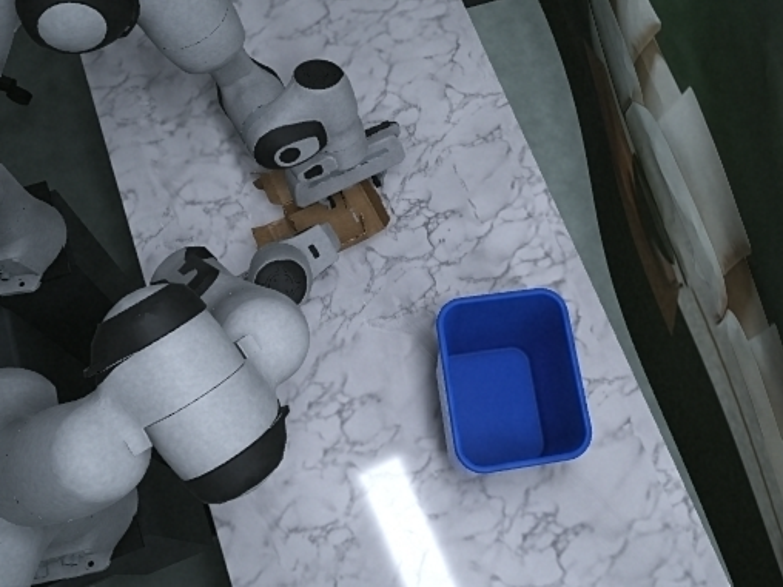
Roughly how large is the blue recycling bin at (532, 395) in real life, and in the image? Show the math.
Real span ≈ 23.9 cm
Edge pixels: (498, 292), (523, 468)
Span in the image = sqrt((523 - 498)^2 + (468 - 292)^2) = 178 px
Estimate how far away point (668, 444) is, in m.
2.176
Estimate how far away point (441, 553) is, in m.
1.321
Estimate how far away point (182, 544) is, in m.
1.563
